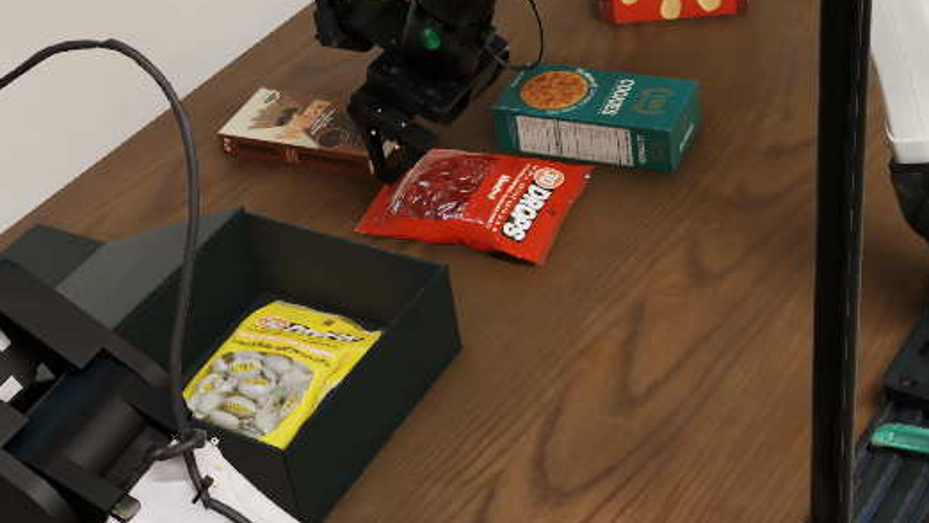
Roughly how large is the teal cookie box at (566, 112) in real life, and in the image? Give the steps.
True size: about 17.2 cm
Edge pixels: (493, 104), (697, 128)
Apparent size = sqrt((697 - 493)^2 + (128 - 104)^2) = 205 px
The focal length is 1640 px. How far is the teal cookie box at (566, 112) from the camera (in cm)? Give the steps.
Depth = focal length * true size / apparent size = 1640 * 17.2 / 205 = 137.6 cm
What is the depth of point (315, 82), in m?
1.519
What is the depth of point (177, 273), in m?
1.166
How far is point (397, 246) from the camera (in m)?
1.299
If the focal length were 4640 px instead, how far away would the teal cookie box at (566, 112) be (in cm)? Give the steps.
Depth = focal length * true size / apparent size = 4640 * 17.2 / 205 = 389.3 cm
